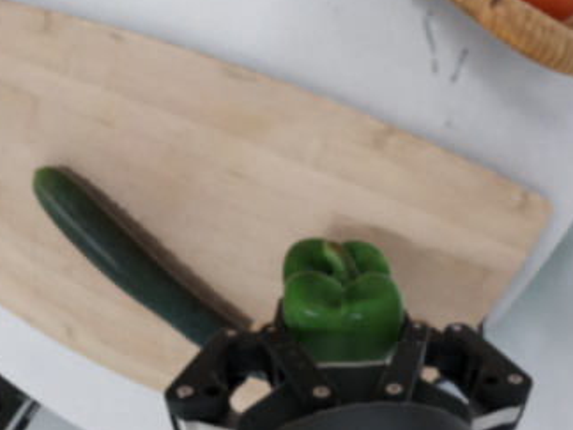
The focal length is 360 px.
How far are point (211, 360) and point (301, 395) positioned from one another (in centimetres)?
4.3

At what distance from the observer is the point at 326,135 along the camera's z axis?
0.748 feet

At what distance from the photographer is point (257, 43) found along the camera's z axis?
0.23 meters

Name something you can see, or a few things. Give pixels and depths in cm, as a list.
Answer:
- dark green cucumber (80, 222): 23.4 cm

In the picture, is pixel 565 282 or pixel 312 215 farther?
pixel 565 282

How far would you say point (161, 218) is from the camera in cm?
26.6

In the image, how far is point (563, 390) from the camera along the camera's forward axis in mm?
292

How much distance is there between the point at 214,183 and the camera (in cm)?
25.0

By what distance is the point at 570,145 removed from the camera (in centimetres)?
22.7

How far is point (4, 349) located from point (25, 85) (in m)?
0.45

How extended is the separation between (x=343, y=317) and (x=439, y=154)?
0.13 m

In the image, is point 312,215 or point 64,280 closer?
point 312,215

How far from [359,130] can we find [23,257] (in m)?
0.35

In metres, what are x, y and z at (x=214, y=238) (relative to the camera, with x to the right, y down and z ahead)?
(-0.054, 0.018, 0.268)

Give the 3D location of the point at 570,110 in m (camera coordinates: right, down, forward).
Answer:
(0.229, -0.080, 0.215)

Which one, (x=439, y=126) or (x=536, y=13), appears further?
(x=439, y=126)

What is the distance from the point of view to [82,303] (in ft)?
1.05

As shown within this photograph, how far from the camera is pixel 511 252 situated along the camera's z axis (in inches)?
9.83
